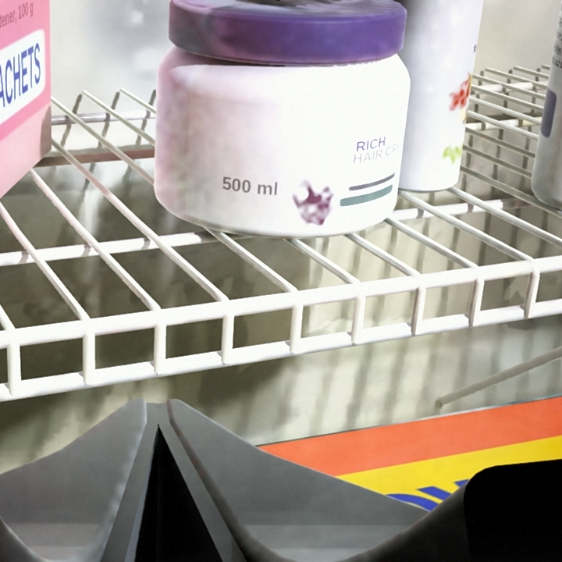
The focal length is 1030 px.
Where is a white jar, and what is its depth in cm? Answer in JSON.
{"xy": [224, 170], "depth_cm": 40.5}
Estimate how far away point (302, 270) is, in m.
0.777
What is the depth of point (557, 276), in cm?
87.0
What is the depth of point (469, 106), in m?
0.774
